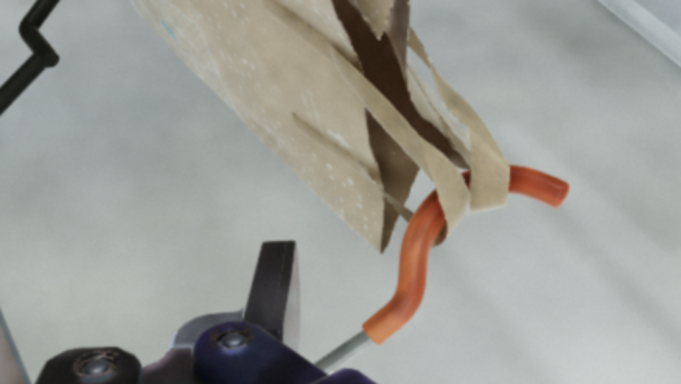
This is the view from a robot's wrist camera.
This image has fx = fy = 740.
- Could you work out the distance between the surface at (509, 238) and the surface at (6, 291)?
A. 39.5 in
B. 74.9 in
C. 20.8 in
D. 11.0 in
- C.
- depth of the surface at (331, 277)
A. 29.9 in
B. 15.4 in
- A.
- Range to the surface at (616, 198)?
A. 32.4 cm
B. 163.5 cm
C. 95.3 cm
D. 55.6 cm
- C.
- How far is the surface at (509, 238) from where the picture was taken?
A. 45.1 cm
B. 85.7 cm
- B.
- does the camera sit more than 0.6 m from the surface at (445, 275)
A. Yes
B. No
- A.
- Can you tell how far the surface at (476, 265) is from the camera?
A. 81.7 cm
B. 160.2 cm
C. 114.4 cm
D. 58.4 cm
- A.
